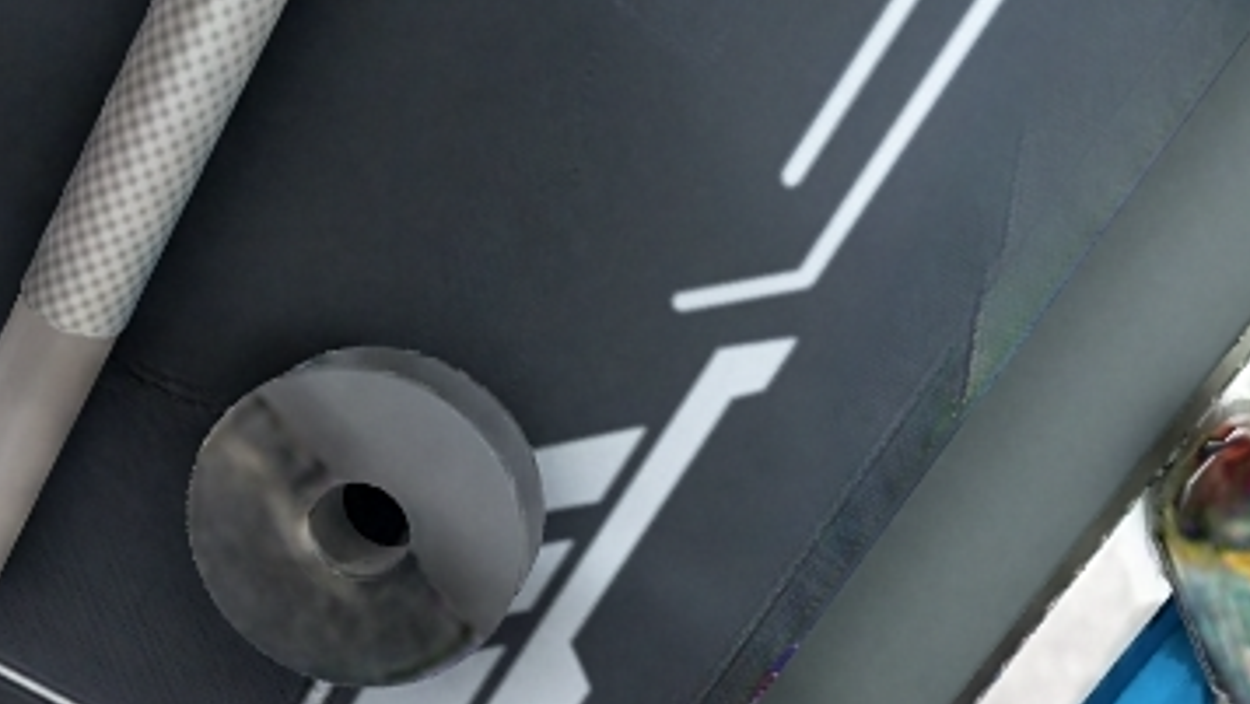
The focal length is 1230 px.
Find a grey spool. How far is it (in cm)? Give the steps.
Location: (260, 478)
Edge pixels: (245, 637), (489, 392)
Size in the image = √((489 − 245)² + (637 − 392)²) = 346 px
Real size ≈ 3.1 cm
Depth = focal length × real size / size in the image = 1230 × 3.1 / 346 = 11.0 cm
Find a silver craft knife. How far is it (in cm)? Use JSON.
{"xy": [218, 50], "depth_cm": 9.6}
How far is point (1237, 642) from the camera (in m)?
0.123
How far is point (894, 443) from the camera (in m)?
0.113
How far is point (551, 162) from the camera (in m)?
0.105
